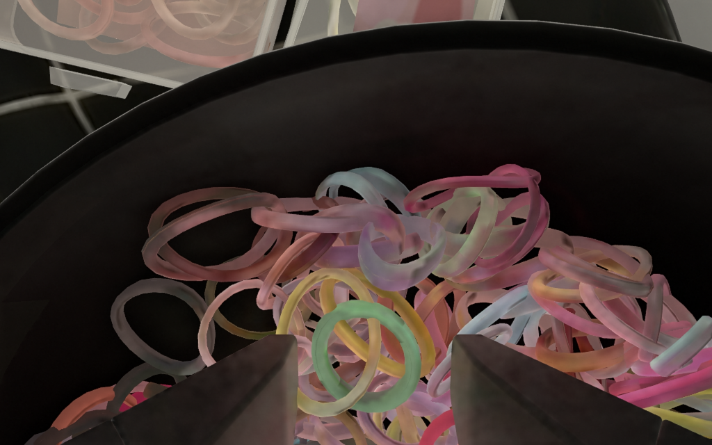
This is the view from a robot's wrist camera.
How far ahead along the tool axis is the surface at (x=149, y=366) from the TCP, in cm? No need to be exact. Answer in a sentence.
The approach-axis offset between the TCP and the surface at (x=149, y=366) is 3 centimetres.
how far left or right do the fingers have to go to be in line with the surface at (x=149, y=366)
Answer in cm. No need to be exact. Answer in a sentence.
The lateral shift required before the jaws line up with the surface at (x=149, y=366) is 4 centimetres to the left.
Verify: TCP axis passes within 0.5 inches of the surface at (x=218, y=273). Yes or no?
No
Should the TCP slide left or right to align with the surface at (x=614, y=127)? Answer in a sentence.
To grasp the surface at (x=614, y=127), the jaws have to slide right.
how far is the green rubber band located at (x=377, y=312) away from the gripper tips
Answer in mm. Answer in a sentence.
The distance separating the green rubber band located at (x=377, y=312) from the fingertips is 14 millimetres.
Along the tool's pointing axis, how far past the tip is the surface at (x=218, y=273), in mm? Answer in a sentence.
The approach depth from the fingertips to the surface at (x=218, y=273) is about 12 millimetres.
